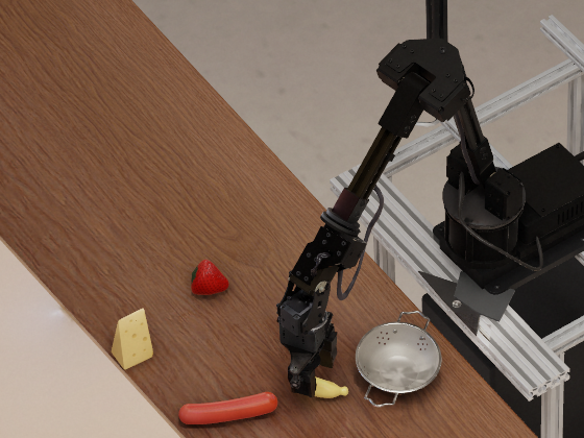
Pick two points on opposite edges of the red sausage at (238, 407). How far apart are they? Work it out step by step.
True size ≈ 11.5 cm
Edges: (179, 416), (277, 402)
Size in pixels = √((277 - 179)² + (416 - 402)²) = 99 px
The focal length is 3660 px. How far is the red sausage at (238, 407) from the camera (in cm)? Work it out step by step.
Distance from the camera = focal length · true size / size in pixels = 3660 · 11.5 / 99 = 425.2 cm
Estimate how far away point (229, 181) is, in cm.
453.7
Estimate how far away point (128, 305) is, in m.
4.408
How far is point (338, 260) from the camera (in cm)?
412.0
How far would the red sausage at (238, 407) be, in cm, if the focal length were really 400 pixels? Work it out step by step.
Distance from the camera = focal length · true size / size in pixels = 400 · 11.5 / 99 = 46.5 cm
